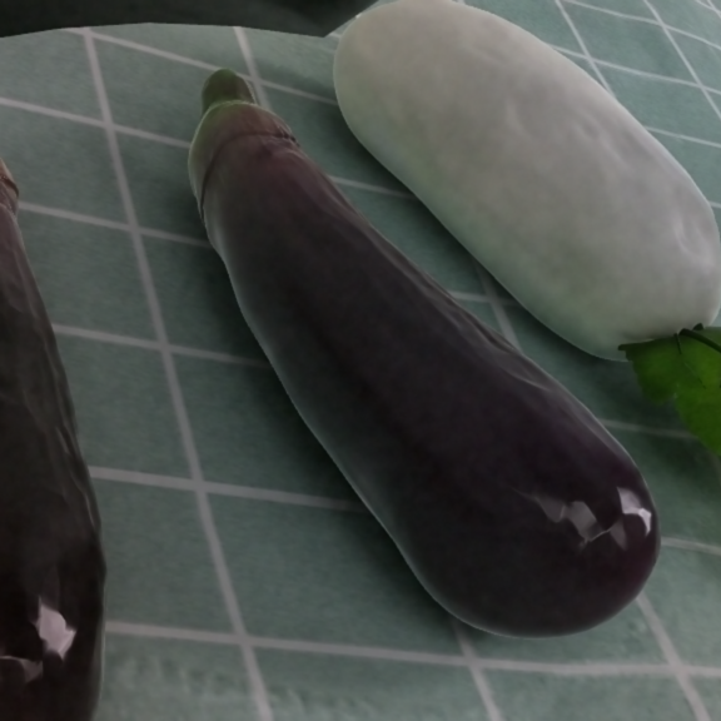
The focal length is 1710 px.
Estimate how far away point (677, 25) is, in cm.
64.1
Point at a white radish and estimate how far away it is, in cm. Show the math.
Location: (537, 165)
Endpoints: (579, 348), (713, 214)
Apparent size = sqrt((713 - 579)^2 + (348 - 214)^2) = 190 px
Actual size ≈ 4.7 cm
Distance = focal length * actual size / apparent size = 1710 * 4.7 / 190 = 42.3 cm
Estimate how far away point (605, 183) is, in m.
0.406
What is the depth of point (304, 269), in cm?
33.9
